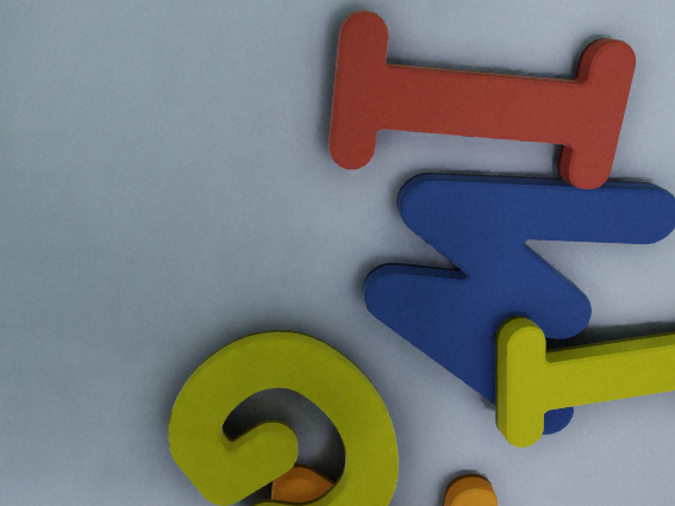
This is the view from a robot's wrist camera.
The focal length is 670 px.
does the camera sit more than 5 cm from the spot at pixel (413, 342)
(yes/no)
yes
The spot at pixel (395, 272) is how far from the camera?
11.2 cm
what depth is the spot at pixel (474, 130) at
10.3 cm
